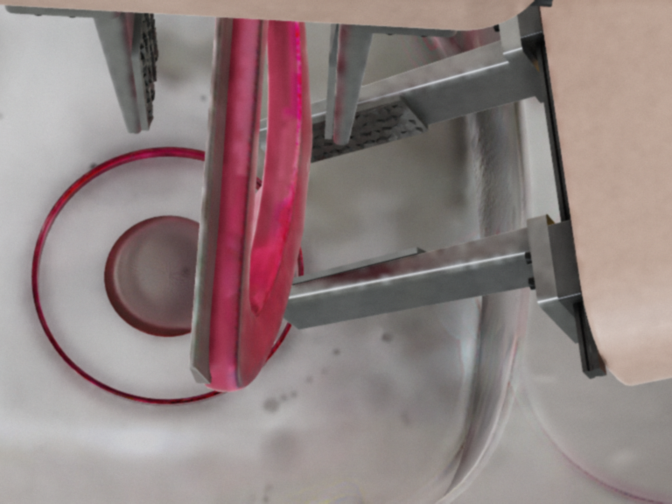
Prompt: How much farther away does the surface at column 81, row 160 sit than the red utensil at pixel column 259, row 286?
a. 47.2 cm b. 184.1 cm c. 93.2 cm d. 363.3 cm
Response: a

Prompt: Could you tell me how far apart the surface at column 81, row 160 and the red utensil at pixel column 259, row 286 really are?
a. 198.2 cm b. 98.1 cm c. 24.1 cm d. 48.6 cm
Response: d

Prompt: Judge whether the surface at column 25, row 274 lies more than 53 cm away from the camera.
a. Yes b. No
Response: a

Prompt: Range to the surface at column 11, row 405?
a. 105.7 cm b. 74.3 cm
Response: a

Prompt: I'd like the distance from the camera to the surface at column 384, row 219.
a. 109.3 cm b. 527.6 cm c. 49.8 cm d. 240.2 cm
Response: a

